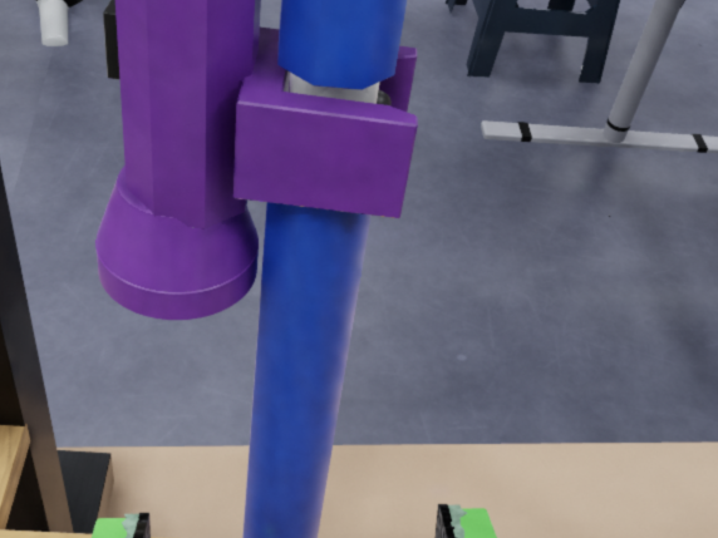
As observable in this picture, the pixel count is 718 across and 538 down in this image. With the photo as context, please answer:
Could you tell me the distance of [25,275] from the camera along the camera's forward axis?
1.65 m

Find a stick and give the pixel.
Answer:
(308,322)

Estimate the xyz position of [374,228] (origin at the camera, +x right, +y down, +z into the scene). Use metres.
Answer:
(0.032, -0.082, 1.847)

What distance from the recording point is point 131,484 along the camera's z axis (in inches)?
15.57

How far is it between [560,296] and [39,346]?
38.12 inches

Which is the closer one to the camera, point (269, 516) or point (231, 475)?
point (269, 516)

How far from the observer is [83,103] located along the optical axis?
6.572 ft

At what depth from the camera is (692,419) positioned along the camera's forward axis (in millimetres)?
1612

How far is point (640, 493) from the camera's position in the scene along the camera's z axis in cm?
42.5

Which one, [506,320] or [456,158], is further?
[456,158]

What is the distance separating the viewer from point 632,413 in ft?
5.26

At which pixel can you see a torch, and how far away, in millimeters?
(177, 238), 136 millimeters

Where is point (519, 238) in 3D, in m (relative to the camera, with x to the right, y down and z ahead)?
(0.332, -0.063, 1.880)

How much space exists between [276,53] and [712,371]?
1720mm

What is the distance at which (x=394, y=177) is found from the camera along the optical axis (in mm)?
126

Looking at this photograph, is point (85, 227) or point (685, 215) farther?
point (685, 215)

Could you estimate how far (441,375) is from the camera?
1610 mm

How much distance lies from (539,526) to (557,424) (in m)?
1.20
